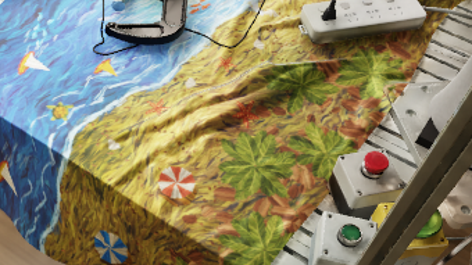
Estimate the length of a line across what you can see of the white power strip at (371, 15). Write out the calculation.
True size: about 22.6 cm
Endpoints: (298, 26), (425, 8)
Apparent size = sqrt((425 - 298)^2 + (26 - 8)^2) = 128 px
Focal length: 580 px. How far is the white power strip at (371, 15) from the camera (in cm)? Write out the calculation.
Depth = focal length * true size / apparent size = 580 * 22.6 / 128 = 102.4 cm
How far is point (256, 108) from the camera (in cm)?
92.2
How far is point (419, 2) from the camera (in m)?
1.07
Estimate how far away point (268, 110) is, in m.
0.93
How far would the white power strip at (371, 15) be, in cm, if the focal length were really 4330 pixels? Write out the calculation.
Depth = focal length * true size / apparent size = 4330 * 22.6 / 128 = 764.5 cm
